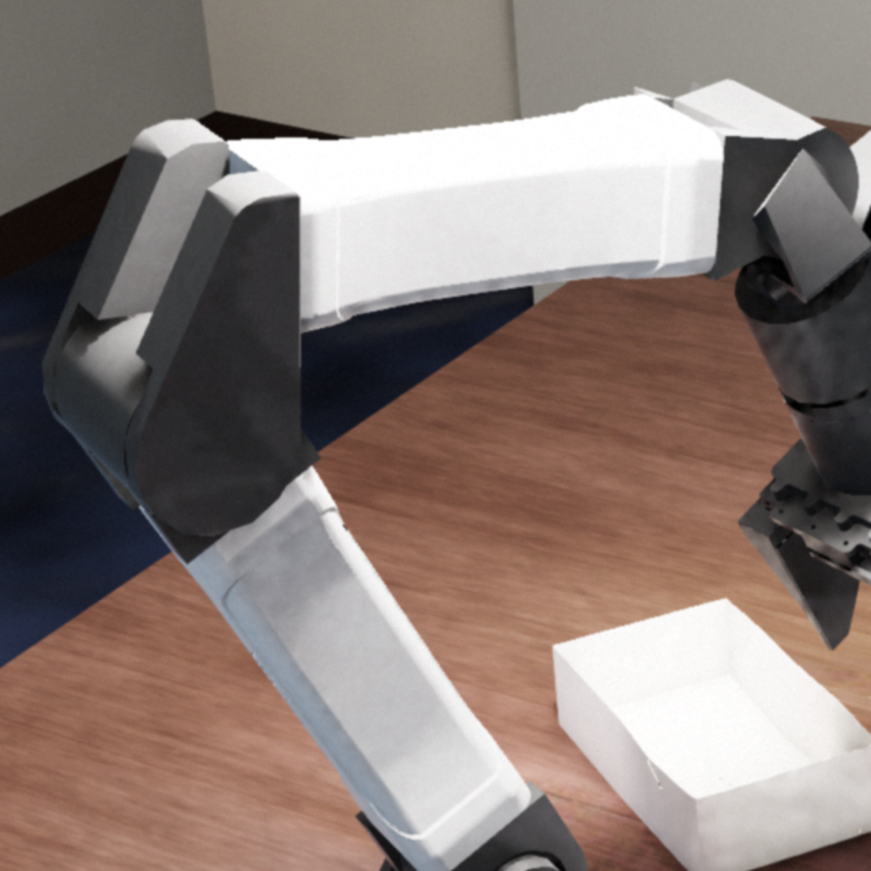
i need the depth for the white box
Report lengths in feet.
5 feet.
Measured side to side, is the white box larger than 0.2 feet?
Yes.
